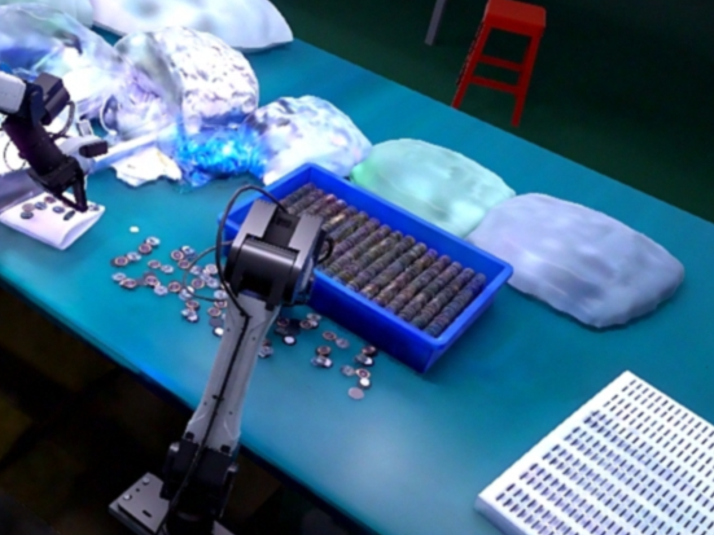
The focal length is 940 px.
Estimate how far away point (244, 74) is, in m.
2.12
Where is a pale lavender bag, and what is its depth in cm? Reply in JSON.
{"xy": [594, 255], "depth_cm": 179.9}
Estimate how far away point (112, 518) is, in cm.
180.3
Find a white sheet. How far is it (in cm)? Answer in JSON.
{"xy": [43, 226], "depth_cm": 174.1}
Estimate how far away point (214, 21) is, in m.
2.39
